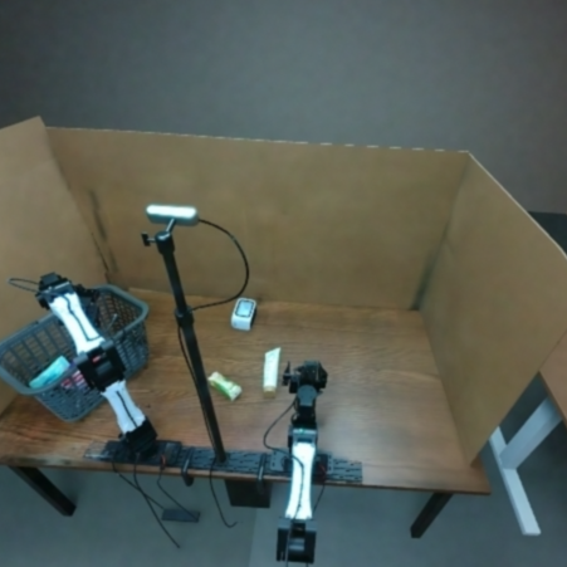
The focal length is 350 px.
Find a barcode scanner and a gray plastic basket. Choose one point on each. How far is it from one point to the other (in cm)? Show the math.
Barcode scanner: at (242, 316), depth ≈ 156.9 cm
Gray plastic basket: at (76, 409), depth ≈ 116.2 cm
Gap across the image ≈ 53.7 cm
Depth gap = 156.9 − 116.2 = 40.7 cm
Total distance = √(gap across the image² + depth gap²) = √(53.7² + 40.7²) = 67.4 cm
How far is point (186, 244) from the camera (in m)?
1.564
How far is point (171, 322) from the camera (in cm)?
160.0
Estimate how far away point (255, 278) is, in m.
1.658
